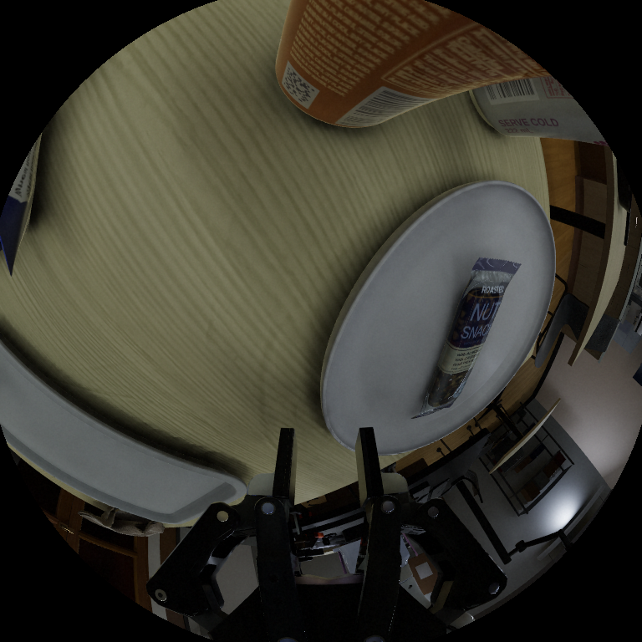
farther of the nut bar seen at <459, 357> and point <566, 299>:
point <566, 299>
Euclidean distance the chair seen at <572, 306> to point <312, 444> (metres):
1.835
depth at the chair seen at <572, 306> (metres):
0.890
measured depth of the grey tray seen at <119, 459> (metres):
0.140
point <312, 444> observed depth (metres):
0.185
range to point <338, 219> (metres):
0.100
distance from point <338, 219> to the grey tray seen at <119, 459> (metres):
0.283
